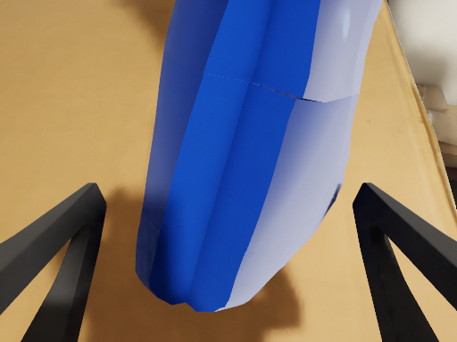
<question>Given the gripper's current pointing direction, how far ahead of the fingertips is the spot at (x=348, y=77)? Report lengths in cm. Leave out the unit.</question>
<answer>2</answer>
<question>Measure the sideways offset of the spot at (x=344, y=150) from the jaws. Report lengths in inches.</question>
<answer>2 to the right</answer>
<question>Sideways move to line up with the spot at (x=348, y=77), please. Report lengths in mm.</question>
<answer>41 to the right</answer>
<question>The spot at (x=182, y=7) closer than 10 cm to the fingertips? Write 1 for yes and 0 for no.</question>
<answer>1</answer>
